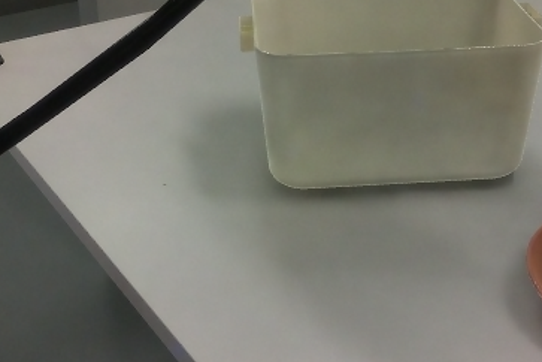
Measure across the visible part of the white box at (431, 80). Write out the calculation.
True size ≈ 23.1 cm
Opposite edges: (259, 90), (538, 75)
Size in pixels = sqrt((538 - 259)^2 + (90 - 75)^2) = 279 px
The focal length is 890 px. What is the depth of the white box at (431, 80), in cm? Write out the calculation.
Depth = focal length * true size / size in pixels = 890 * 23.1 / 279 = 73.7 cm
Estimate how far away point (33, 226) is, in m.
2.237
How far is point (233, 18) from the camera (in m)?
1.236
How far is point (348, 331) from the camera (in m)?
0.616
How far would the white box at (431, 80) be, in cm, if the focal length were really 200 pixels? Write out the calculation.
Depth = focal length * true size / size in pixels = 200 * 23.1 / 279 = 16.6 cm
